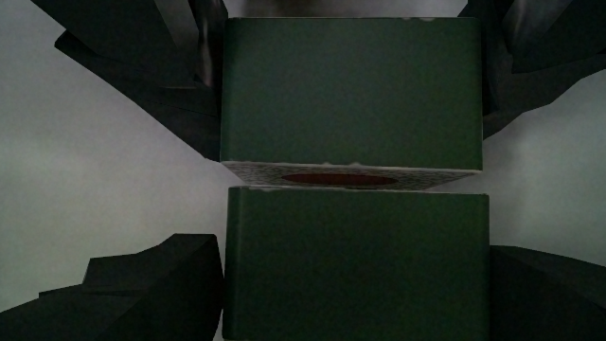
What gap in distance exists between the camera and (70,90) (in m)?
0.122

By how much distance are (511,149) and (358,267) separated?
0.182 feet

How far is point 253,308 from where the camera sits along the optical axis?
0.080 metres

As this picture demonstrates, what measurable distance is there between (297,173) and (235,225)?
1.6 centimetres

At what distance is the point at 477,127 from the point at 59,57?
0.282 ft

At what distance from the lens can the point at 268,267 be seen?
0.266 ft

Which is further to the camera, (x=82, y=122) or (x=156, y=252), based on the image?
(x=82, y=122)

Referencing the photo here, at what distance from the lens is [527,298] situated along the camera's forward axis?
7.4 cm

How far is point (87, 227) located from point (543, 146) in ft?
0.305

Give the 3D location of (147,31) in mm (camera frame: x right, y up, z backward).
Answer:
(-18, 16, -69)

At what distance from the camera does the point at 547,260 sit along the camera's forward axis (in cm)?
7.6

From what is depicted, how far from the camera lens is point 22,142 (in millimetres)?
121

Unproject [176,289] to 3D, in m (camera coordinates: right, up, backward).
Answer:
(-0.015, -0.014, -0.069)

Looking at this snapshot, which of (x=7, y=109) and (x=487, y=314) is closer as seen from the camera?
(x=487, y=314)

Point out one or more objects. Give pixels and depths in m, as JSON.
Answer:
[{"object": "sushi slice", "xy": [284, 109], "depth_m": 0.083}]

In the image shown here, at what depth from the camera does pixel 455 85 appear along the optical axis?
0.084 metres

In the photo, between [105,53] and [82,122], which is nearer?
[105,53]

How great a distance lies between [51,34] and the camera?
0.123 metres
